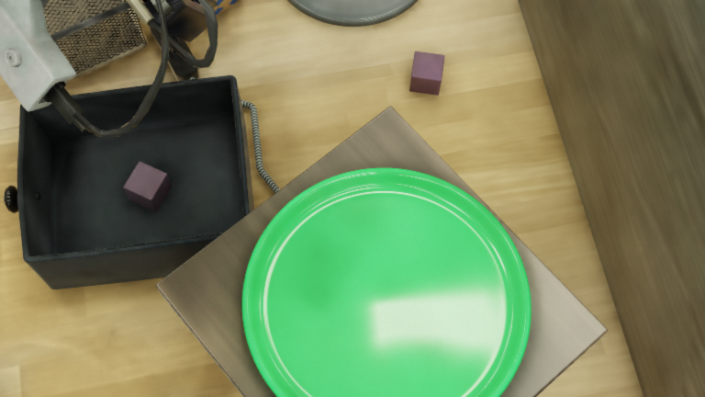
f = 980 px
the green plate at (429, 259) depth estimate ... 23.9 inches
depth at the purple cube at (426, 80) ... 31.7 inches
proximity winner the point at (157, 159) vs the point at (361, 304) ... the point at (361, 304)
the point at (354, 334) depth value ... 23.1 inches
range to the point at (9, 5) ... 24.6 inches
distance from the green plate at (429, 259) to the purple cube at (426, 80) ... 9.4 inches
